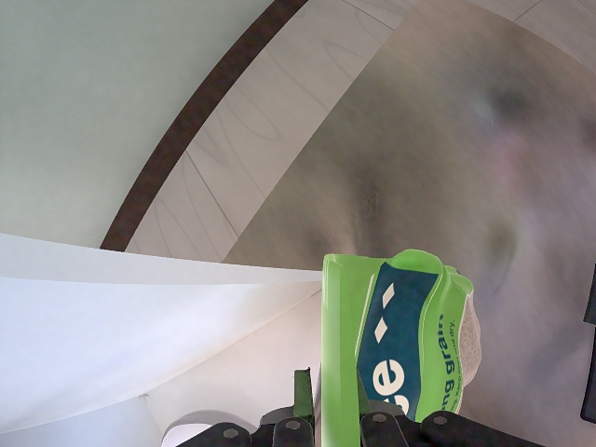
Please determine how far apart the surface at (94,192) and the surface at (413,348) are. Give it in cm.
Around 70.8 cm
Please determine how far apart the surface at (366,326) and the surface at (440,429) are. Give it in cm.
Around 12.0 cm
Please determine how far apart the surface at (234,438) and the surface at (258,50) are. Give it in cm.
Around 84.1 cm
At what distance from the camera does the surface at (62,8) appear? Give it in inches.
Around 12.2 in
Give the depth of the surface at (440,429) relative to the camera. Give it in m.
Around 0.069 m
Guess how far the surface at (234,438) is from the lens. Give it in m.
Around 0.071 m
